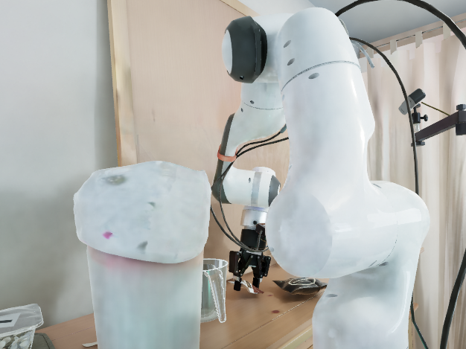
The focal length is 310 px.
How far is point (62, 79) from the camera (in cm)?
79.3
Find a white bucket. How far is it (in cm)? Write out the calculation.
Pixel: (141, 323)
Edges: (94, 318), (200, 321)
Size in the image = √((200 − 94)² + (321 − 318)²) = 106 px
Actual size ≈ 16.4 cm
Distance from the camera = focal length × actual size ÷ size in the image = 310 × 16.4 ÷ 106 = 48.0 cm
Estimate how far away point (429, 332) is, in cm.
201.4
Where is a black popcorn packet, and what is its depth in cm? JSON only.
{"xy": [298, 286], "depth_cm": 81.4}
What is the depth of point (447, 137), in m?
1.958
